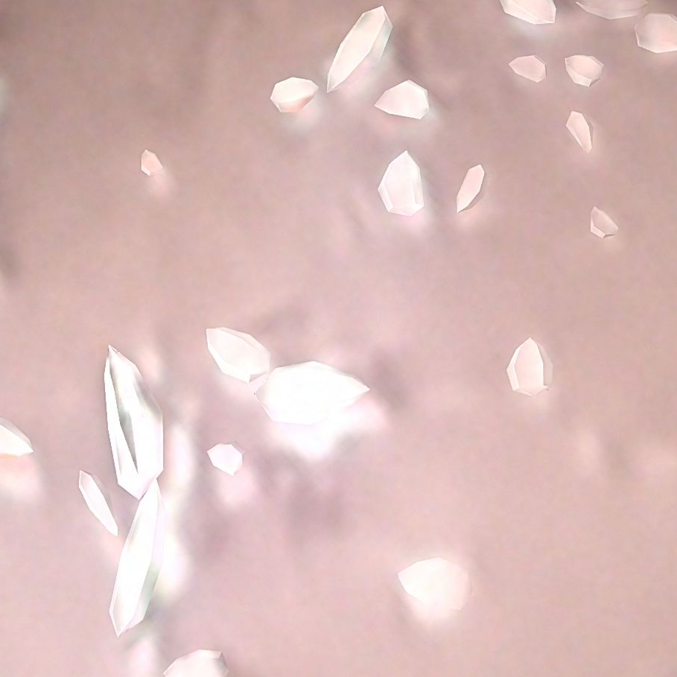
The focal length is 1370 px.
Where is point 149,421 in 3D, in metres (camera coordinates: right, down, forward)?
(-0.035, 0.015, 0.255)

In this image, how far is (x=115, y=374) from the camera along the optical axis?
0.260 meters

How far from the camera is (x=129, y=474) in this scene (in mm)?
253

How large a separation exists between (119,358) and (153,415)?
0.014m

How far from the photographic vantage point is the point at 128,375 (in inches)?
10.22

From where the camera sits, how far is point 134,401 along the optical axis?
10.13 inches

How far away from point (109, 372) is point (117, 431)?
0.039 ft

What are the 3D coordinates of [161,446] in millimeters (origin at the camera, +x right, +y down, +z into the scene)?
(-33, 20, 254)

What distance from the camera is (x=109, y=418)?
25.9 cm

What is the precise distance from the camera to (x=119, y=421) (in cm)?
25.7

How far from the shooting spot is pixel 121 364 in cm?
26.1

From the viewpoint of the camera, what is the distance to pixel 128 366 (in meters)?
0.260
